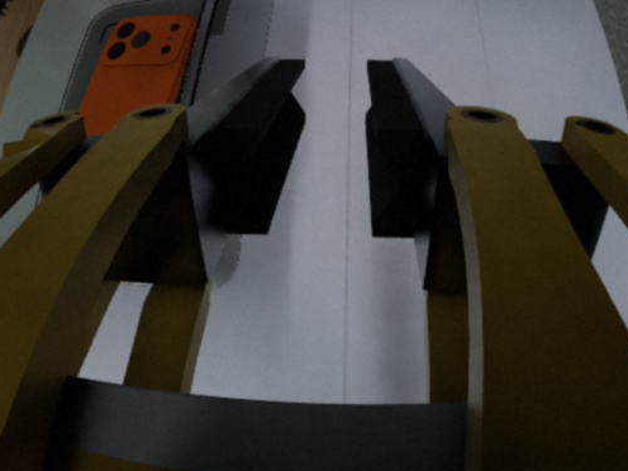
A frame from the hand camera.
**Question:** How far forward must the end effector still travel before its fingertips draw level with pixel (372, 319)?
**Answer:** Around 4.6 cm.

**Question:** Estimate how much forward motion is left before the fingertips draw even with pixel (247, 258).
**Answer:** Around 7.2 cm.

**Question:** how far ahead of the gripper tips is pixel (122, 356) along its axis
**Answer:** Around 3.0 cm.

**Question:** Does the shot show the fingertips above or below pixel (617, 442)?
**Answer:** Above.

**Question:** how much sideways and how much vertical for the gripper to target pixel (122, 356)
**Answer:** 13.7 cm left, 15.6 cm down.

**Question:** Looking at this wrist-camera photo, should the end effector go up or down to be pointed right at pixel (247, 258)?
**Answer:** Down.

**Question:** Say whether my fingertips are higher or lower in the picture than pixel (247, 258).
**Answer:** Higher.

